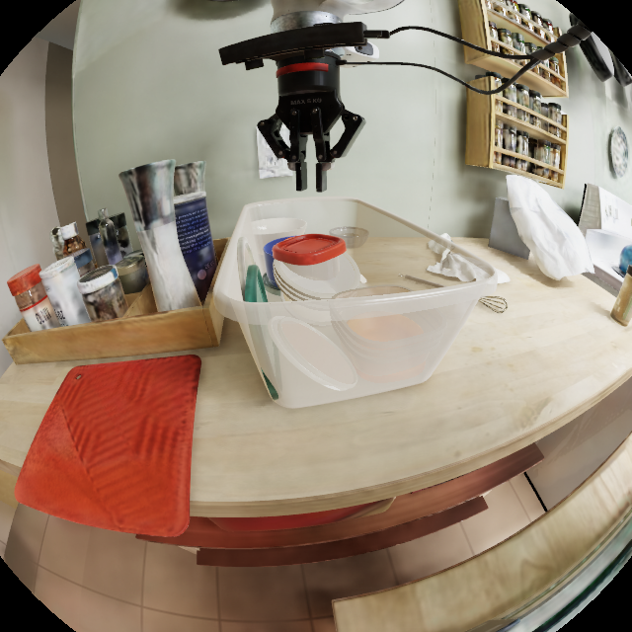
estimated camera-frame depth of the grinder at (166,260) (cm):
25.7
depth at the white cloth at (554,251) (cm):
38.5
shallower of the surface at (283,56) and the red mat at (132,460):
red mat at (132,460)
